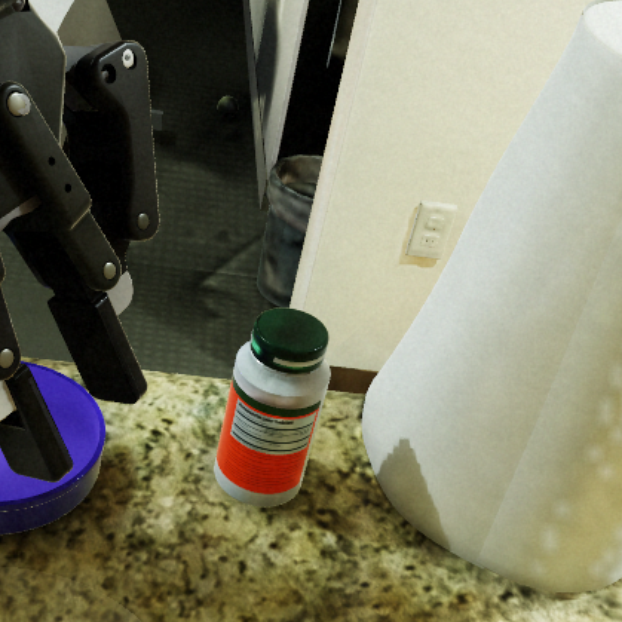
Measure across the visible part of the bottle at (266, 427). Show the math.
Real size ≈ 4.9 cm
Edge pixels: (224, 417), (312, 438)
Apparent size = √((312 - 224)² + (438 - 417)²) = 90 px
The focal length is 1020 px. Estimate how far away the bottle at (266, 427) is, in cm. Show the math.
Depth = focal length · real size / apparent size = 1020 · 4.9 / 90 = 55.5 cm
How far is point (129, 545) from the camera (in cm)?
52.6
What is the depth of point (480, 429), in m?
0.515
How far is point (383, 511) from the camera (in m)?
0.577
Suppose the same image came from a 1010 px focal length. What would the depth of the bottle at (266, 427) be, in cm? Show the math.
Depth = focal length · real size / apparent size = 1010 · 4.9 / 90 = 55.0 cm
